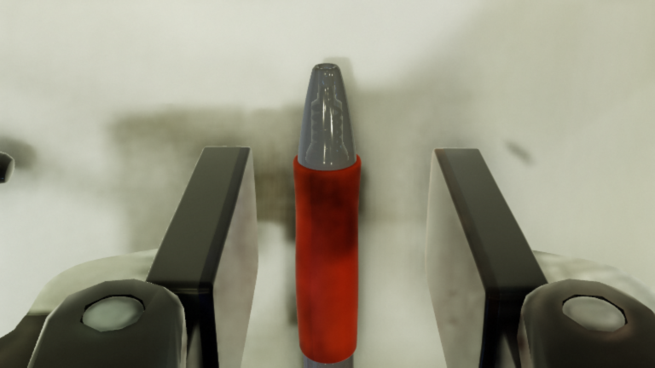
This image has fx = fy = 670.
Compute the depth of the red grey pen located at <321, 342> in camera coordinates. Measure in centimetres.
12.0 centimeters
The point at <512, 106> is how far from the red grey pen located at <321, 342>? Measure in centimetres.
5.3 centimeters
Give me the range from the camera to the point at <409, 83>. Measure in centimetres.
11.2 centimeters
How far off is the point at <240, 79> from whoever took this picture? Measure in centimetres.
11.2 centimeters
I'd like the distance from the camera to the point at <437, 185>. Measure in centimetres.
9.3 centimeters
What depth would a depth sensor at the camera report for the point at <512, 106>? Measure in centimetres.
11.5 centimeters
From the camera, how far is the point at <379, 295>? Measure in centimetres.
13.0 centimeters
